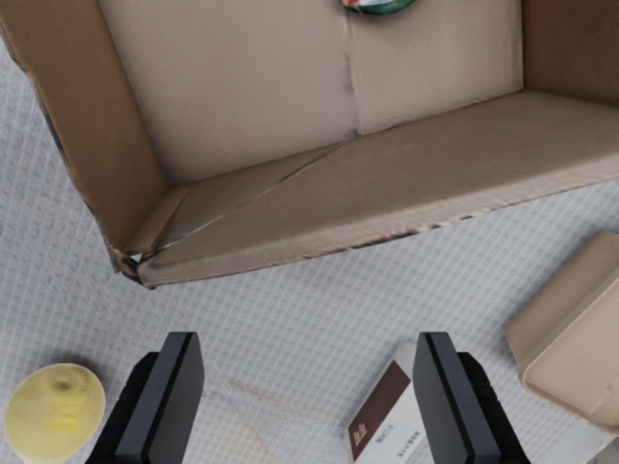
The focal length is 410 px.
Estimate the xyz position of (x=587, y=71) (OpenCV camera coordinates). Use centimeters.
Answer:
(14.1, -8.2, 20.7)

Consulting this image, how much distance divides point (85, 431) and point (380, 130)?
296mm

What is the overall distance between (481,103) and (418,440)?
0.835 ft

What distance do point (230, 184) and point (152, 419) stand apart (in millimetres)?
177

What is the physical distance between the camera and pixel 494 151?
19.5cm

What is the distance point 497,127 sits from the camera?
0.713ft

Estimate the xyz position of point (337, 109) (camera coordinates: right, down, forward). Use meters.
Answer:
(0.018, -0.077, 0.257)

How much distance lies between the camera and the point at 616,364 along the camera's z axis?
29.0 centimetres

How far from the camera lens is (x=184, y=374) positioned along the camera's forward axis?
10.3cm

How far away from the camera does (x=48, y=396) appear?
282 millimetres

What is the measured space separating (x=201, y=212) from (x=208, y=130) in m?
0.07

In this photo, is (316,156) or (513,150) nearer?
(513,150)

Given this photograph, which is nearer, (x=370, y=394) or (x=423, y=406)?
(x=423, y=406)

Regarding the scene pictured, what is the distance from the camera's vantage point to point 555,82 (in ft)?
0.75

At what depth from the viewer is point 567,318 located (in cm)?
26.8

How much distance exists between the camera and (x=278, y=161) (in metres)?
0.26

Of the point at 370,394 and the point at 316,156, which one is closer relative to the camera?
the point at 316,156
